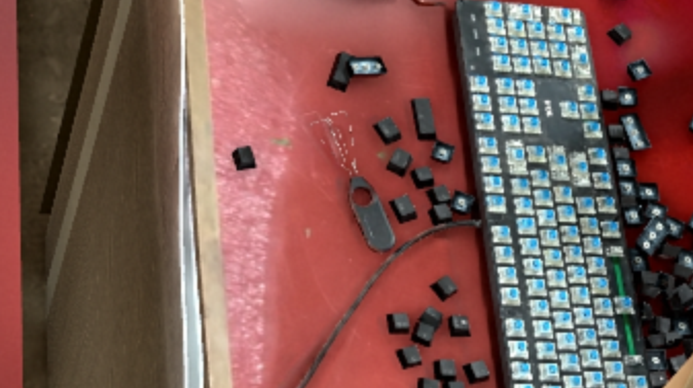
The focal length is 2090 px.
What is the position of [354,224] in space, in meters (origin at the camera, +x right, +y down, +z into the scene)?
(0.007, 0.026, 1.766)

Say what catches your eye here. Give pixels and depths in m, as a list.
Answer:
- curved upright sheet [116,144]: 2.006 m
- keyboard [552,159]: 1.823 m

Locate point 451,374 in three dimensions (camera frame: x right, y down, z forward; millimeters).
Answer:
(85, 147, 1706)

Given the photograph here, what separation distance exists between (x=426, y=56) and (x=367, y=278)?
23.8 cm

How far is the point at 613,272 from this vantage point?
1.79 metres

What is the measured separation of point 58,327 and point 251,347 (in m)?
0.75

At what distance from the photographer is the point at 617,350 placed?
174.3cm

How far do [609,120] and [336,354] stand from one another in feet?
1.19

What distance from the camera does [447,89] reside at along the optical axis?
1.86m

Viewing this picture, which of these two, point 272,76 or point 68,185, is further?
point 68,185

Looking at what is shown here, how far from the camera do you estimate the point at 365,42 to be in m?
1.86

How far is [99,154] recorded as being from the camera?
211.0 centimetres

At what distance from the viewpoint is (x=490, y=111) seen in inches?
72.08

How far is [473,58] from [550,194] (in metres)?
0.14

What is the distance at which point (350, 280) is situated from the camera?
173.9 centimetres

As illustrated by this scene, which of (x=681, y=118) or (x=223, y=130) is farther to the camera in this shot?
(x=681, y=118)

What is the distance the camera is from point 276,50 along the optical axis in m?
1.83

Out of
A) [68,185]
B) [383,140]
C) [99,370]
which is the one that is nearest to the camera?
[383,140]
